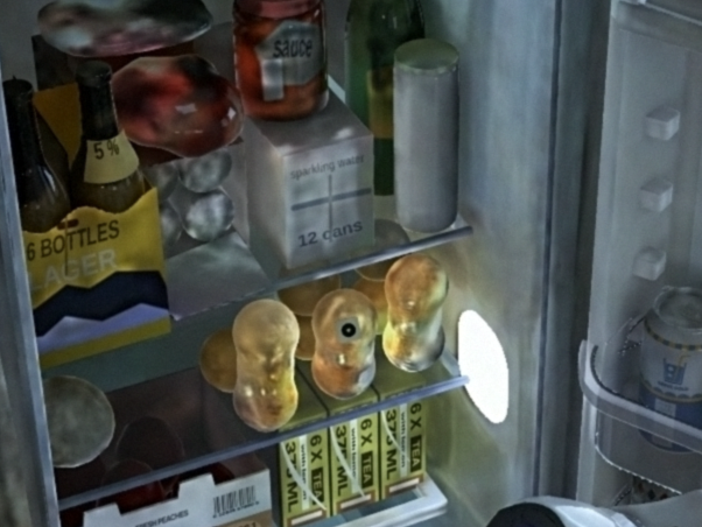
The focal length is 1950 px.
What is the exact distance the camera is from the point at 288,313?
1.705m

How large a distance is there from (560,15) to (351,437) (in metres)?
0.559

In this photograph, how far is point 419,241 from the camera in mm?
1690

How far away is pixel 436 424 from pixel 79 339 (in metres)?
0.494

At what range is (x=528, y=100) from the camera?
1550mm

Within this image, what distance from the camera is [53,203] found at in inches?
58.39

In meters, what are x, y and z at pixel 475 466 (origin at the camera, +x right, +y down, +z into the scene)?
(0.119, 0.195, 1.871)

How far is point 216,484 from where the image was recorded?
1.851m

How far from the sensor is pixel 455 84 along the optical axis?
1.628 m

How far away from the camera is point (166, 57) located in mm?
1640

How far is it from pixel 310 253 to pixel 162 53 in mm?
214

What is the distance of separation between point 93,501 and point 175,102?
19.07 inches

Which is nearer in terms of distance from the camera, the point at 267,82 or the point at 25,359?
the point at 25,359

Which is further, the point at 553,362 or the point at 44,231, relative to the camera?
the point at 553,362

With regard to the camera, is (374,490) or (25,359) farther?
(374,490)

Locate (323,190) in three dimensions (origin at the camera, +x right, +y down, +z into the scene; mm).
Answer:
(-23, -61, 1632)

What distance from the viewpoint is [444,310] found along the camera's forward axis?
1.838m
